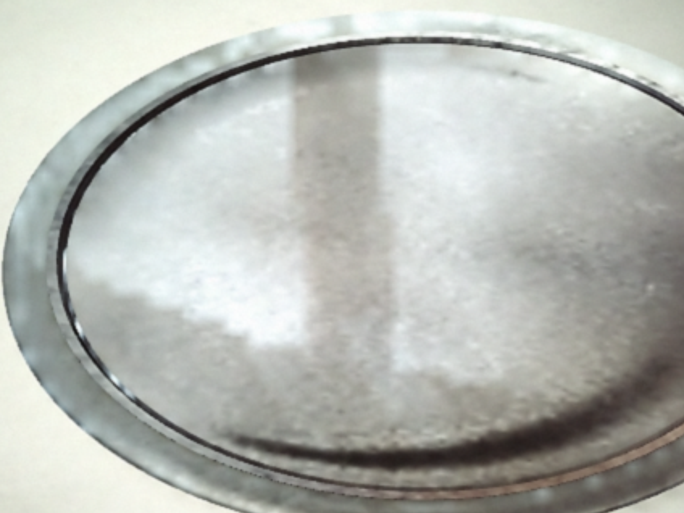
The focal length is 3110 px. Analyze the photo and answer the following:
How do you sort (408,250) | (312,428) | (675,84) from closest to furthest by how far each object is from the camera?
(312,428) < (408,250) < (675,84)

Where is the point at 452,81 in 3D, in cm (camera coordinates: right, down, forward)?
(2.5, -3.9, 69.5)

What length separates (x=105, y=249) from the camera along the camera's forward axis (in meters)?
0.649

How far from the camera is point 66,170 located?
26.38 inches

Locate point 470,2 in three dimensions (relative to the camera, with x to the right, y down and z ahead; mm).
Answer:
(30, -59, 721)

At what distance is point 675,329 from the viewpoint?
627 millimetres

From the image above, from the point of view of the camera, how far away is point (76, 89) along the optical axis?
0.696 meters

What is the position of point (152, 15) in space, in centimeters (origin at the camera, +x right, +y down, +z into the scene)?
(-4.4, -5.6, 71.8)

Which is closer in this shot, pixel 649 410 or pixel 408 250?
pixel 649 410

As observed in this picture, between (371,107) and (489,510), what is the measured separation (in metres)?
0.132

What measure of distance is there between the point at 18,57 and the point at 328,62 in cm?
7.1

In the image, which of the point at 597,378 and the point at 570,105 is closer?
the point at 597,378

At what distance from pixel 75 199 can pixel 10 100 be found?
38 millimetres

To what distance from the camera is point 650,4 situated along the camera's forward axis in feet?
2.361

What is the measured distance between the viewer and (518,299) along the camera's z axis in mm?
635

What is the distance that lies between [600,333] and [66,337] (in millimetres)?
108

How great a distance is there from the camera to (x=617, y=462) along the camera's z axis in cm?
59.5

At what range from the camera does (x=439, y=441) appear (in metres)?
0.601

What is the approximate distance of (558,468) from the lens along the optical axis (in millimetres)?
595

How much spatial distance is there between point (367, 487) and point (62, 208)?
0.353ft

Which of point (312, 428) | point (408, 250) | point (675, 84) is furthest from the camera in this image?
point (675, 84)

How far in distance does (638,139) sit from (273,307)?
0.097m

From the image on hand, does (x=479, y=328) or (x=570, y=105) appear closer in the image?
(x=479, y=328)
